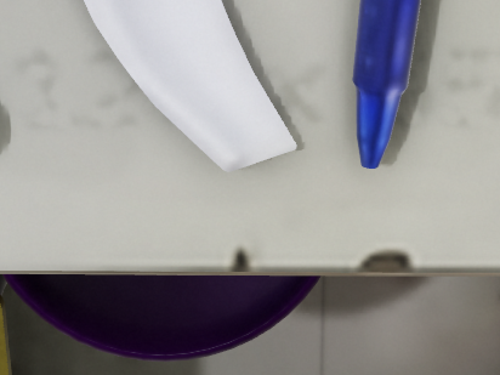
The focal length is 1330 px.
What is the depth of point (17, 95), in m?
0.28
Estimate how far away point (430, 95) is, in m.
0.28
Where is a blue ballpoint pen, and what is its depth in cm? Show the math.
Position in the image: (386, 67)
Edges: (358, 21), (416, 29)
Apparent size = sqrt((416 - 358)**2 + (29 - 21)**2) = 59 px
True size ~ 1.2 cm
Distance from the camera = focal length * true size / apparent size = 1330 * 1.2 / 59 = 27.1 cm
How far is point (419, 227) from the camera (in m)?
0.29
